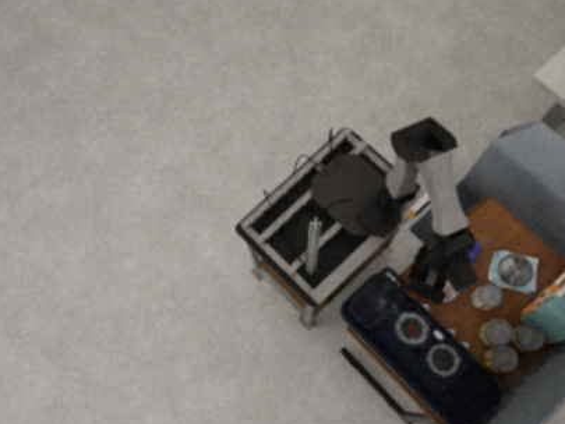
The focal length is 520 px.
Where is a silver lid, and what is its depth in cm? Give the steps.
Location: (514, 267)
Opposite edges: (496, 271), (532, 271)
Size in the image = 532 − 496 = 36 px
Real size ≈ 9.9 cm
Distance from the camera = focal length × real size / size in the image = 520 × 9.9 / 36 = 143.0 cm
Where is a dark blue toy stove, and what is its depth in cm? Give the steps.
Location: (442, 389)
Opposite edges: (359, 287), (488, 415)
Size in the image = √((488 − 359)² + (415 − 287)²) = 182 px
Real size ≈ 46.2 cm
Distance from the camera = focal length × real size / size in the image = 520 × 46.2 / 182 = 132.0 cm
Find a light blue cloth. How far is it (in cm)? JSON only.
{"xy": [493, 276], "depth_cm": 146.6}
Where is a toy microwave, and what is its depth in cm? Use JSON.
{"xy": [551, 311], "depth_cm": 128.5}
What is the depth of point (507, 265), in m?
1.46
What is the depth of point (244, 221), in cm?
157.6
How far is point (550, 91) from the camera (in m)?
1.58
